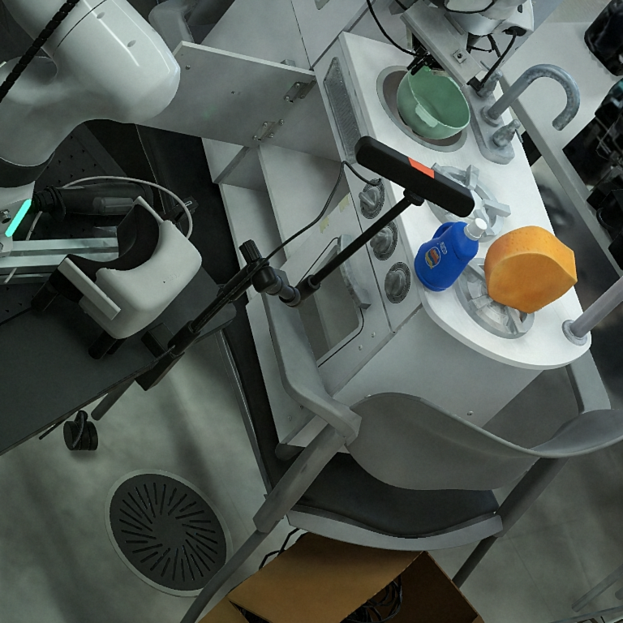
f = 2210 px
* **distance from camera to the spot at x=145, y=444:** 3.8 metres
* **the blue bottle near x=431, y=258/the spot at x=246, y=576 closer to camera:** the blue bottle near x=431, y=258
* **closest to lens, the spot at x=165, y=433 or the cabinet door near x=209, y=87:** the cabinet door near x=209, y=87
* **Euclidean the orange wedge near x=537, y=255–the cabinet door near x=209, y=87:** 0.6 metres
